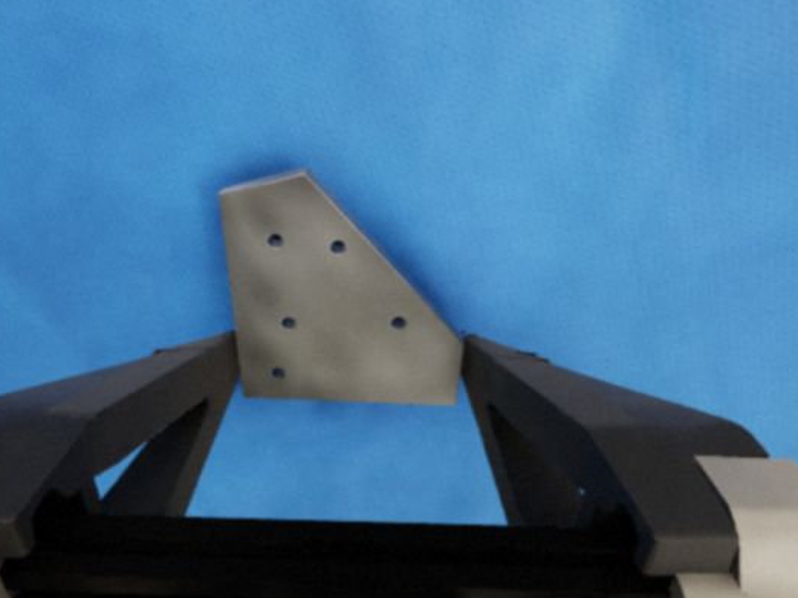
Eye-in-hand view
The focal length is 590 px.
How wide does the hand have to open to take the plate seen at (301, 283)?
Best guess: 4.6 centimeters.
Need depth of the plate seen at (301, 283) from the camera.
Depth: 14.8 centimeters.
